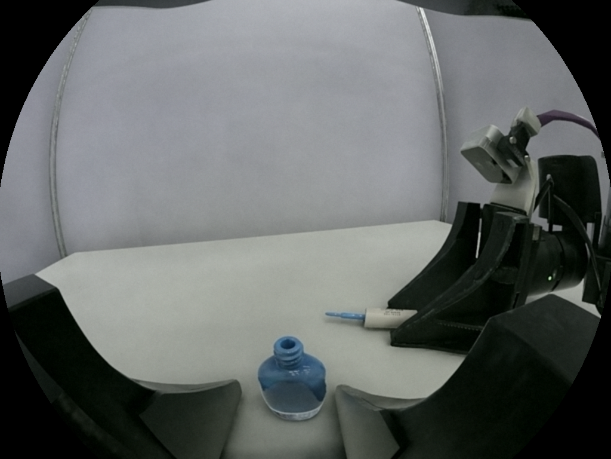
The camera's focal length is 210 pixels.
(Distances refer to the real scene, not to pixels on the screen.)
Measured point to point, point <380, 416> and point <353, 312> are 15.3 cm apart.
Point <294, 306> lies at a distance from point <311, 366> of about 12.2 cm.
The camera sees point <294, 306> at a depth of 19.9 cm.
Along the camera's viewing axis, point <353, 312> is 18.3 cm out.
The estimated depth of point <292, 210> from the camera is 48.6 cm.
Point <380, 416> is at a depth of 3.6 cm.
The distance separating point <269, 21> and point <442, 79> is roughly 56.4 cm.
